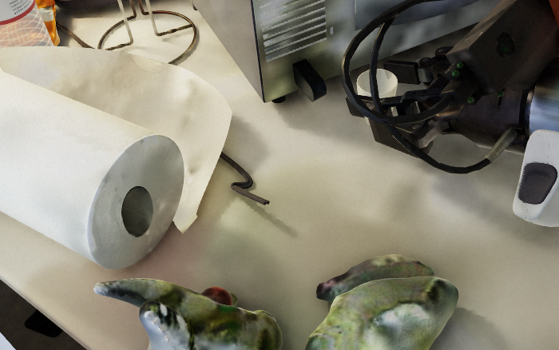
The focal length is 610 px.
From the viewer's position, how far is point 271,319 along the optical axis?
1.468ft

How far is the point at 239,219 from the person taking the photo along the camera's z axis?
0.562m

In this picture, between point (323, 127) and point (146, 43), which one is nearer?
point (323, 127)

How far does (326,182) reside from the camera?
0.583 m

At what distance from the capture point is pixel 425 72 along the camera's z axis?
594mm

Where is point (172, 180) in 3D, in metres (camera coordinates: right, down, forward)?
(-0.094, 0.005, 0.534)

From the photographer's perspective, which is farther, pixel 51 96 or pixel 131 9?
pixel 131 9

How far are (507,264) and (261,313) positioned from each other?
8.18 inches

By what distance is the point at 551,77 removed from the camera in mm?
454

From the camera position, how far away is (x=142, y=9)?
789 mm

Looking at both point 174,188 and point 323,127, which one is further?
point 323,127

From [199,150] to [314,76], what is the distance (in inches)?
5.30

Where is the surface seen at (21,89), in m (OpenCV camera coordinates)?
(-0.229, -0.076, 0.531)

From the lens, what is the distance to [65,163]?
466mm

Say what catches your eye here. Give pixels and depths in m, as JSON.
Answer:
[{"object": "power cord", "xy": [236, 187], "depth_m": 0.576}, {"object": "paper towel roll", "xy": [51, 125], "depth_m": 0.489}, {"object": "water bottle", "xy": [9, 5], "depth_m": 0.625}]

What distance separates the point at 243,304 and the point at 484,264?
0.199m

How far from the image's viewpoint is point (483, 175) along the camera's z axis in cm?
57.4

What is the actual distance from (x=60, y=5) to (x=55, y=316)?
1.530 ft
